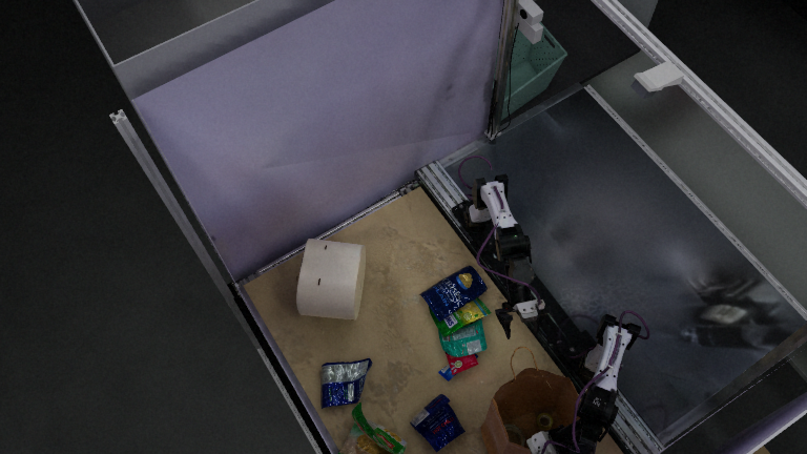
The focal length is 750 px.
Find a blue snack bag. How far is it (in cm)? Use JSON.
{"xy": [340, 389], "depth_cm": 229.8}
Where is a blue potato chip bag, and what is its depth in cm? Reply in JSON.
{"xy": [441, 292], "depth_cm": 241.9}
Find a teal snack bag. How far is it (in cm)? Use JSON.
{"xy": [453, 343], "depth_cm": 236.6}
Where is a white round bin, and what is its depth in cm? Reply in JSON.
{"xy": [337, 270], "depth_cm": 223.8}
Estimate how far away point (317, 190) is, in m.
2.405
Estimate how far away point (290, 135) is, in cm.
209.6
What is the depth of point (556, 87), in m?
2.852
